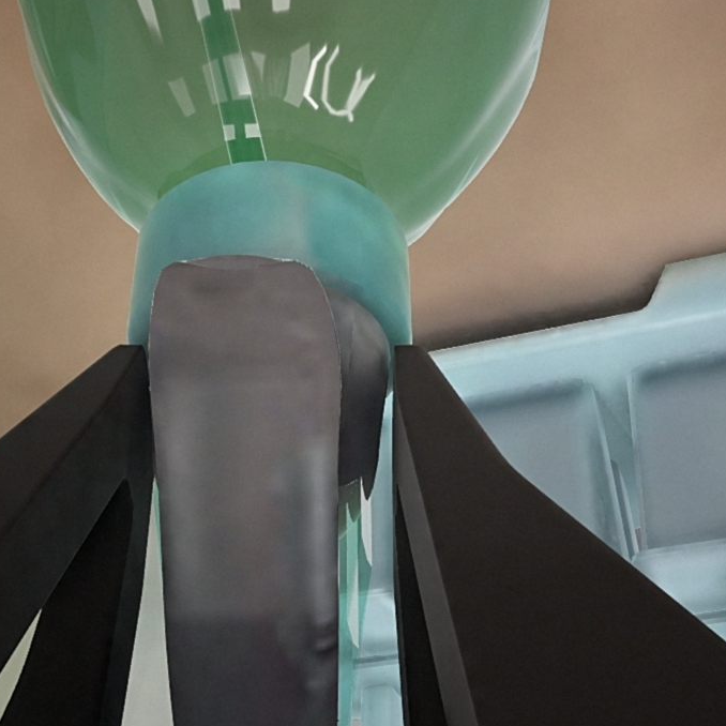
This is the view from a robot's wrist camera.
**Question:** Depth check: is point (601, 690) in front of point (137, 464) from the camera's point of view?
**Answer:** yes

**Question:** Camera-wise, point (601, 395) or point (671, 708), which is closer?
**Answer:** point (671, 708)

**Question:** Say the depth of point (293, 285).
**Answer:** 9.1cm

**Question:** Give me the range from the camera to point (240, 647).
**Answer:** 10.1cm

**Question:** Tell me the distance between the camera and point (253, 590).
**Answer:** 10.0cm

